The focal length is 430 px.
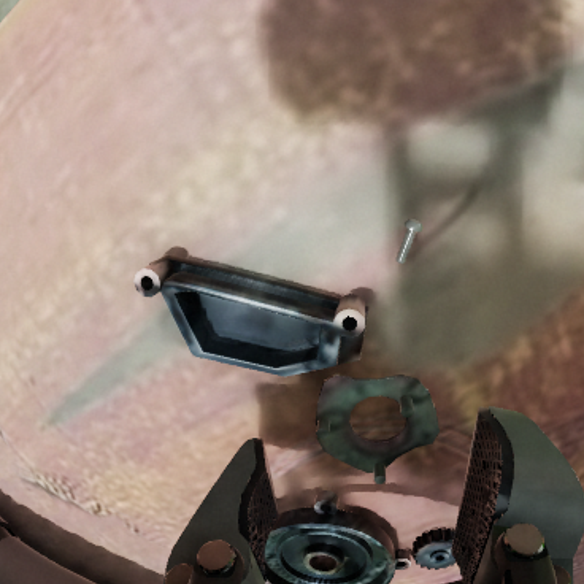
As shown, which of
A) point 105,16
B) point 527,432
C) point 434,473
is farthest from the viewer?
point 434,473

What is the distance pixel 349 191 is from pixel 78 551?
22.3 cm

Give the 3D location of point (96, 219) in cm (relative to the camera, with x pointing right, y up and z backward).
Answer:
(-6.0, 2.4, -12.1)

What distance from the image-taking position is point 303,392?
0.422 feet

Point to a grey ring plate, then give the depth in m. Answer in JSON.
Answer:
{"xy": [413, 432], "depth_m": 0.125}

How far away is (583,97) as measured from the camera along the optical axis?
3.45 inches

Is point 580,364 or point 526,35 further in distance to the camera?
point 580,364

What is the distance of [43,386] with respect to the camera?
0.146 meters

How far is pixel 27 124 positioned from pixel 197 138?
6.2cm

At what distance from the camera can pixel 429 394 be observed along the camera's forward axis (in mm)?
120

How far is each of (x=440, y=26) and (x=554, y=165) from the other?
4.7 cm

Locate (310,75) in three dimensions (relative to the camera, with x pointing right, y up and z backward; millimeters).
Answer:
(3, 55, -100)

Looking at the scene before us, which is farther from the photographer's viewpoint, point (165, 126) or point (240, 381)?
point (240, 381)

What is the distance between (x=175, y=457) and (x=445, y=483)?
0.324 ft

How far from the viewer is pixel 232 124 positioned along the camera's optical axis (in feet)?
0.351

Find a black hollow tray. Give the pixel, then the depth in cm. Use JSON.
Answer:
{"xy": [278, 334], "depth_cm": 11.8}

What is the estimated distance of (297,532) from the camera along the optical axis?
0.467 ft

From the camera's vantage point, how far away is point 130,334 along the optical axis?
0.132m

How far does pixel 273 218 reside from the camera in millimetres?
113
